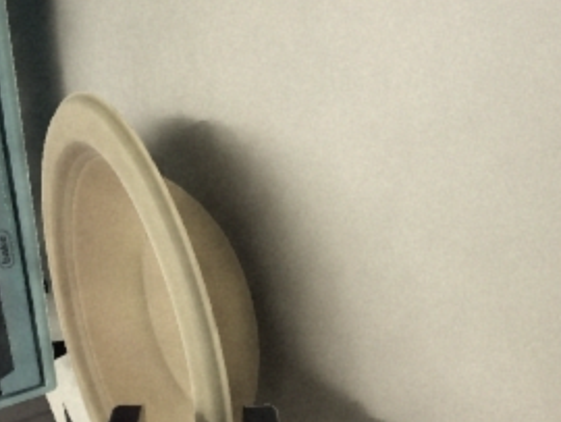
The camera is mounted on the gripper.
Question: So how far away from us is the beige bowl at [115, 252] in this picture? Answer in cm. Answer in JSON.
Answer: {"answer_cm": 18.9}

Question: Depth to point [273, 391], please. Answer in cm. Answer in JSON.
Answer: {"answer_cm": 12.5}

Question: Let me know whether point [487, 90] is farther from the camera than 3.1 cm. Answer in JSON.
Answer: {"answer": true}

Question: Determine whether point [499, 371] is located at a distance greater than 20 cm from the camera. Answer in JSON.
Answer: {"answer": false}

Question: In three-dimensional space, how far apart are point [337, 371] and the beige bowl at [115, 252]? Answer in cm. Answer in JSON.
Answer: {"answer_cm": 12.8}

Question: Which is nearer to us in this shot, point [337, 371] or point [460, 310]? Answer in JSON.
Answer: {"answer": "point [460, 310]"}

